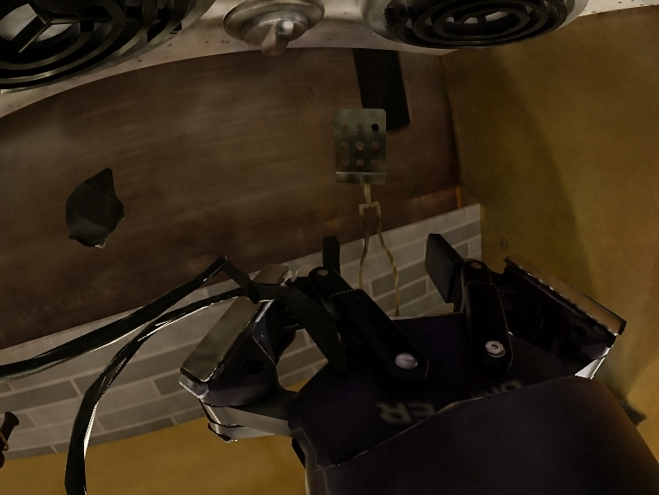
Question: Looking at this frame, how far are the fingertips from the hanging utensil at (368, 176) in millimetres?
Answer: 40 millimeters

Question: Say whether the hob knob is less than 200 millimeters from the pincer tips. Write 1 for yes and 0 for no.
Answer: 1

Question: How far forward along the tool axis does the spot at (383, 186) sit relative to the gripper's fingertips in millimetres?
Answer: 89 millimeters

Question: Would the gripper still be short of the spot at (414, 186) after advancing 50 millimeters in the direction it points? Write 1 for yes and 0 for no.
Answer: 1

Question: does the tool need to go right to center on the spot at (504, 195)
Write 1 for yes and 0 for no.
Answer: 1

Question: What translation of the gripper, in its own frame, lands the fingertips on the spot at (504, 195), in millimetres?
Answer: Right by 125 millimeters, then up by 11 millimeters, then forward by 78 millimeters

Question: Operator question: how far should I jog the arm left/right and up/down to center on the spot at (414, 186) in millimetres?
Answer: Right by 47 millimeters, then up by 10 millimeters

